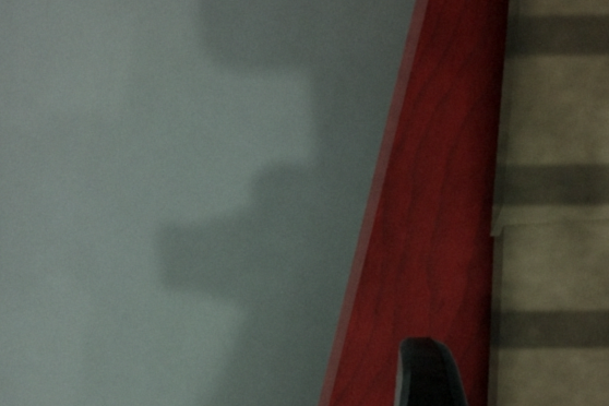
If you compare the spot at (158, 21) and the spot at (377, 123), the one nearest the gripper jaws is the spot at (377, 123).
